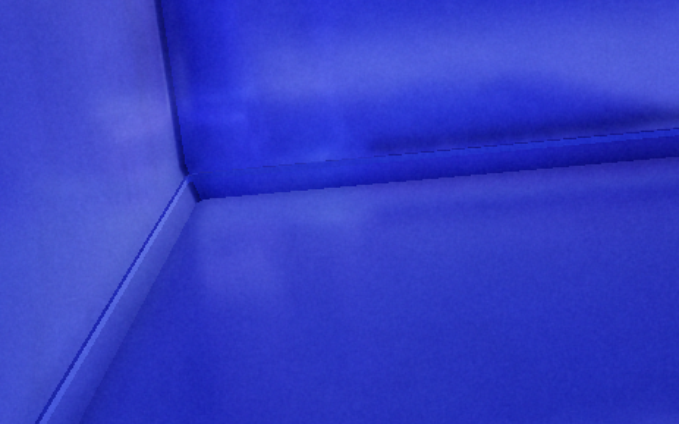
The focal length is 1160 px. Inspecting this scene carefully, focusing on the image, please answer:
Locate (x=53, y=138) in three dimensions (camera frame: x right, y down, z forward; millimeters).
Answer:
(-66, -17, 263)

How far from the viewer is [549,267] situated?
1.006ft

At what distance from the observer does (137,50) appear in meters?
0.347

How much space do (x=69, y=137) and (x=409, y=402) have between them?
0.336 feet

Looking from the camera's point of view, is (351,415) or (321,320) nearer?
(351,415)

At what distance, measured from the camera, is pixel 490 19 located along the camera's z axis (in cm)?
37.7

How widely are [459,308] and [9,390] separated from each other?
0.114 m

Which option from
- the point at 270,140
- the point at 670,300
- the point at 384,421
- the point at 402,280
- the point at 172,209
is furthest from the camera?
the point at 270,140

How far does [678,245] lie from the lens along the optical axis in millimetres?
312

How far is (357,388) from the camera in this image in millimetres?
253

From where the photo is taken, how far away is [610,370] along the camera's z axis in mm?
250

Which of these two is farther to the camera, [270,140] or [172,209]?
[270,140]

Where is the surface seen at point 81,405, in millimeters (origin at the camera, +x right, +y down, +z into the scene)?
(-57, 43, 255)

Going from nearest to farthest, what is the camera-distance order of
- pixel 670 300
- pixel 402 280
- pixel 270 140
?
pixel 670 300, pixel 402 280, pixel 270 140

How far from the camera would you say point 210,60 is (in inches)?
15.14

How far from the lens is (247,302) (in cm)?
30.4

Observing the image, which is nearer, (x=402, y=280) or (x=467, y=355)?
(x=467, y=355)

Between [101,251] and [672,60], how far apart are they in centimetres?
19.7

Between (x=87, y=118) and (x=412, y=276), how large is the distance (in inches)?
3.74

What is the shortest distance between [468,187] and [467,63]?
0.134ft

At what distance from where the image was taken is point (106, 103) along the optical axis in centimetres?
30.9

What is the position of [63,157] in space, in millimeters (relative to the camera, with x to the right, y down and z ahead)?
(-65, -13, 269)

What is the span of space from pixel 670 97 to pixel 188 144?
0.525ft
